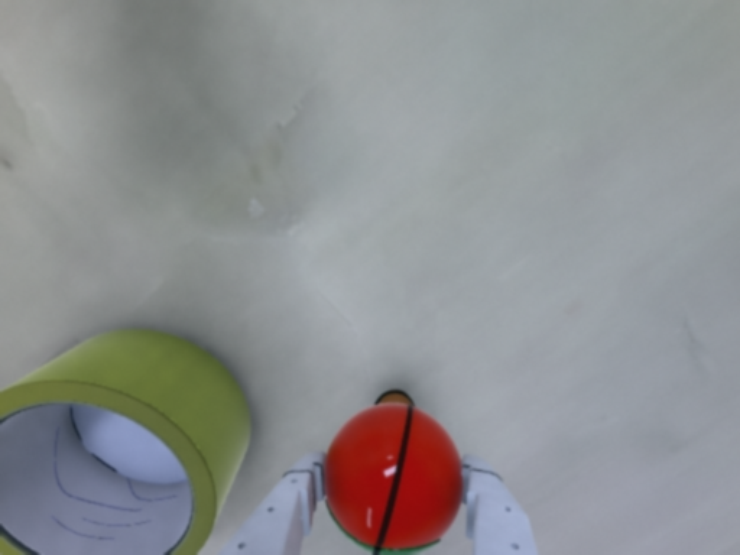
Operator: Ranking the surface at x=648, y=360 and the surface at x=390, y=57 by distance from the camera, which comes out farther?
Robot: Measured from the camera, the farther of the surface at x=648, y=360 and the surface at x=390, y=57 is the surface at x=648, y=360.
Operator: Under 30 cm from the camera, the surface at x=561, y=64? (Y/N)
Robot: Y
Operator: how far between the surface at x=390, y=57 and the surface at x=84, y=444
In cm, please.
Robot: The surface at x=84, y=444 lies at a distance from the surface at x=390, y=57 of about 23.3 cm.
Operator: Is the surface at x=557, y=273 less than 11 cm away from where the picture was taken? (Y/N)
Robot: N
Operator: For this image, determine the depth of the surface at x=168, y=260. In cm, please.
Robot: The surface at x=168, y=260 appears at a camera distance of 16.1 cm.
